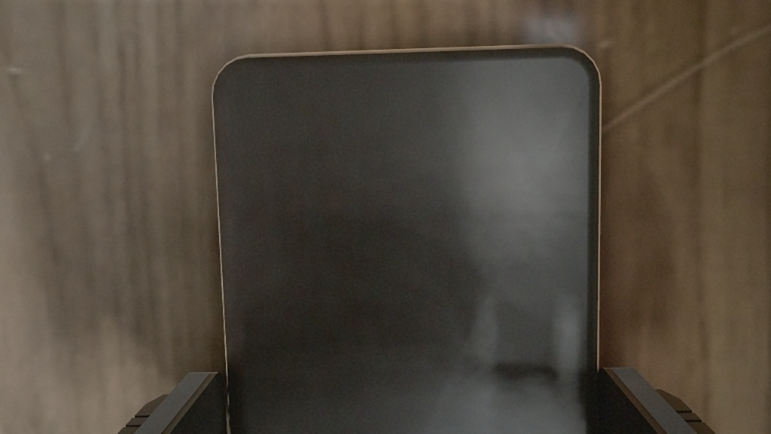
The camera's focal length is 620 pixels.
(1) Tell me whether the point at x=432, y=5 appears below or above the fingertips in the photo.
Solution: In the photo, the point at x=432, y=5 is above the fingertips.
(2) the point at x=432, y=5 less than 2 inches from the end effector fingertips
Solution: No.
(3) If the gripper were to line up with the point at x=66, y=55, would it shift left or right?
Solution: Left, judging by the image.
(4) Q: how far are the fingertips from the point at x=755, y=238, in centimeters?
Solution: Approximately 9.0 centimeters.
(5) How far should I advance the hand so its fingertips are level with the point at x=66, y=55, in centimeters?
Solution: Still 1.0 centimeters.
